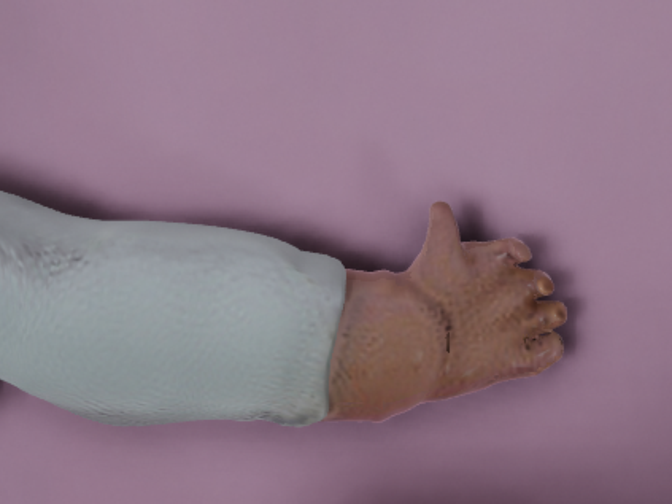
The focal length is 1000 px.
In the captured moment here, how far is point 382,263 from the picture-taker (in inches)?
11.60

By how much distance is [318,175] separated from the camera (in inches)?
11.74

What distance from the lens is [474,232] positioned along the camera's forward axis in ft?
0.971

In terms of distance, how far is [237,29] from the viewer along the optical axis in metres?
0.304

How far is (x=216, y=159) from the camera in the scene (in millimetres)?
299

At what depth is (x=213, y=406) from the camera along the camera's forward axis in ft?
0.849

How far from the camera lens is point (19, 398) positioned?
0.289 m

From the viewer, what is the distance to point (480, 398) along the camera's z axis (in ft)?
0.950

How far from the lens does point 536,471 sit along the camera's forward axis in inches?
11.30
